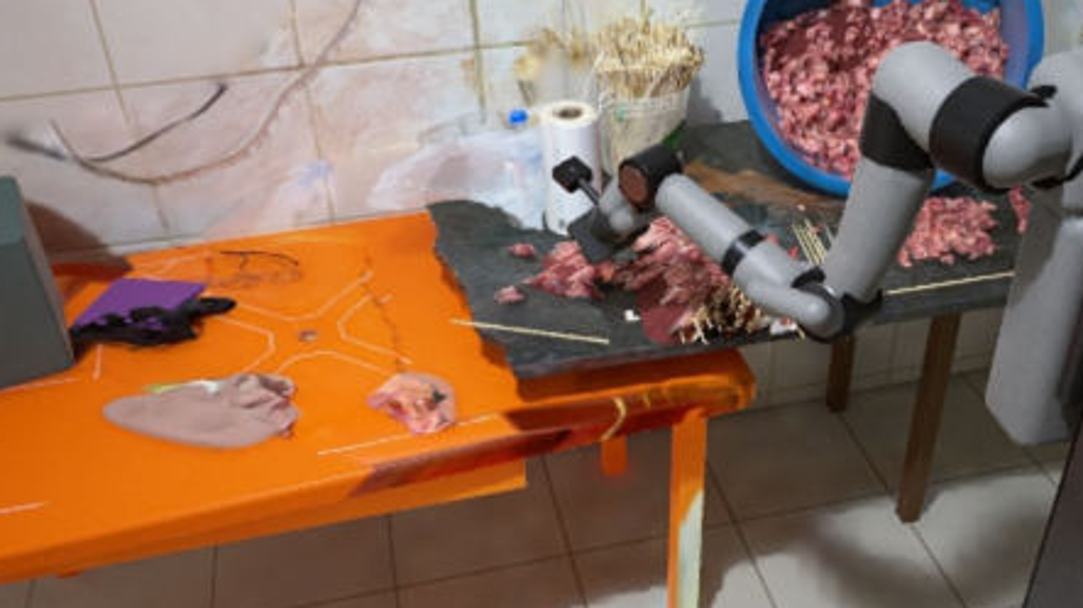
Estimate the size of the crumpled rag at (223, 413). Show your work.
Actual size: about 22.5 cm
Edges: (131, 429), (288, 402)
Size in the image = sqrt((288 - 131)^2 + (429 - 402)^2) = 159 px
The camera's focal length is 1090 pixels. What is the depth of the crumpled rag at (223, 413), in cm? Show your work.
Depth = focal length * actual size / size in the image = 1090 * 22.5 / 159 = 154.2 cm
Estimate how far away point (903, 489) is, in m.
2.30
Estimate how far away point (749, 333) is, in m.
1.58
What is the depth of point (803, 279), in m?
1.20
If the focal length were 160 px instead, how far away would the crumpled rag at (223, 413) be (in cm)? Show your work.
Depth = focal length * actual size / size in the image = 160 * 22.5 / 159 = 22.6 cm
